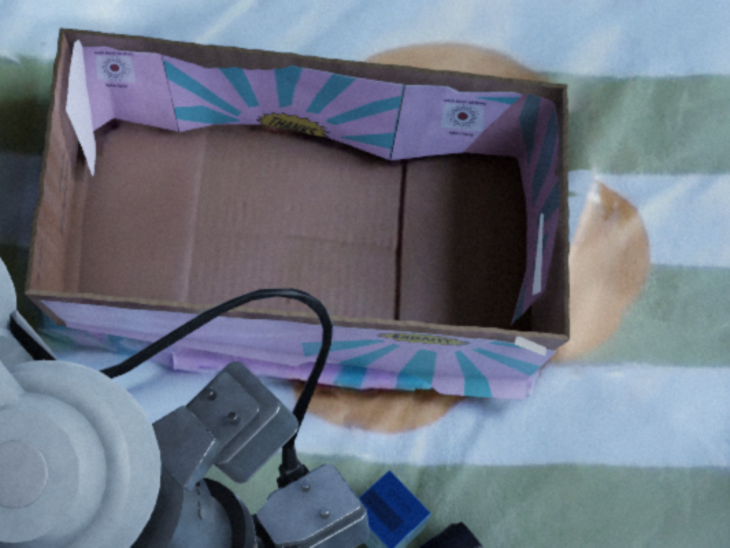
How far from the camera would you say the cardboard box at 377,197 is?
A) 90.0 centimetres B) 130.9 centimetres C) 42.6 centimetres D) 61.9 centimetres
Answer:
A)
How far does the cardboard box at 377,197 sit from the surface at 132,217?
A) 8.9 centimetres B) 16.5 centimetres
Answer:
B)
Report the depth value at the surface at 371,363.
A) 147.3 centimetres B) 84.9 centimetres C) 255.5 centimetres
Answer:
B)
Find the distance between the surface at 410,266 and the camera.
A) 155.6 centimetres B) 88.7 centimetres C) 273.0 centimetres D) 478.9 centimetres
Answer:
B)
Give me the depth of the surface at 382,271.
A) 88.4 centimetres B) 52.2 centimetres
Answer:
A)
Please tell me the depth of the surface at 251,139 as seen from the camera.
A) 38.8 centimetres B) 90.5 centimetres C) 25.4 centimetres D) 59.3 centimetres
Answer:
B)
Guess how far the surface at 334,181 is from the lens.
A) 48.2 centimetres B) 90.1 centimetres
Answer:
B)
